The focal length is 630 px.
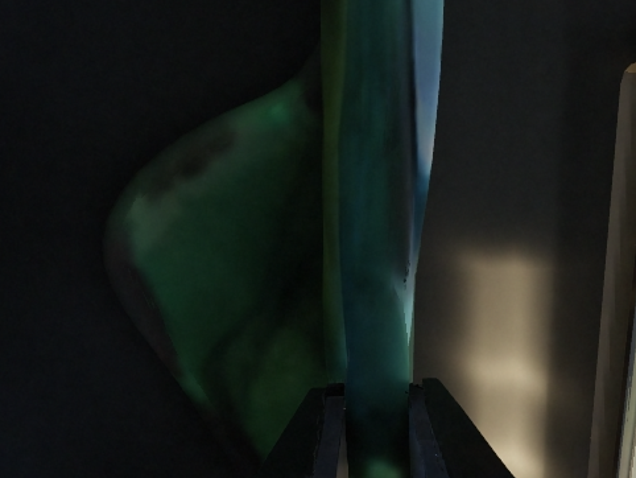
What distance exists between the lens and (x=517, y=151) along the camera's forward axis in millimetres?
187

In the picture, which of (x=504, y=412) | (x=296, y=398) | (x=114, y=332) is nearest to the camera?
(x=114, y=332)

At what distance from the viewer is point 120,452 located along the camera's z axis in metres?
0.142

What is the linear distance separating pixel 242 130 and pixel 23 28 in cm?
4.0

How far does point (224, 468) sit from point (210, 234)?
2.51 inches

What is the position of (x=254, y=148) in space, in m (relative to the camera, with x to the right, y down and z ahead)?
(-0.013, -0.018, 0.131)

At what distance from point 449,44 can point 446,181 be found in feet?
0.122

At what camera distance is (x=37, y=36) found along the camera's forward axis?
0.109m

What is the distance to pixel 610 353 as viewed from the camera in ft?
0.829

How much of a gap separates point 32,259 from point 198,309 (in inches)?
1.27

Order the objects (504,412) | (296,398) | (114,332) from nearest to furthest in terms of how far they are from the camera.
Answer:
(114,332)
(296,398)
(504,412)

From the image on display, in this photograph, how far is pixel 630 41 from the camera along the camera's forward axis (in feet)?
0.670

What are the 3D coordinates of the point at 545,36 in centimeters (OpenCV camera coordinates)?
(6.7, -6.0, 17.9)

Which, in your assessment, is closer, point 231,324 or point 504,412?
point 231,324

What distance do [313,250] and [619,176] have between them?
13.6 cm

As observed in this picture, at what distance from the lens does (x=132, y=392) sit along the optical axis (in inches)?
5.48

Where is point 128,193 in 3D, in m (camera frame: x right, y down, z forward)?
(-0.034, -0.009, 0.122)

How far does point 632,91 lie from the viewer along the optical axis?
8.10 inches

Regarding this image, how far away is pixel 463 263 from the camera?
0.619 feet

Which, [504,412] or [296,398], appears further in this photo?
[504,412]

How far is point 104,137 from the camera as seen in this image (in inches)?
4.70
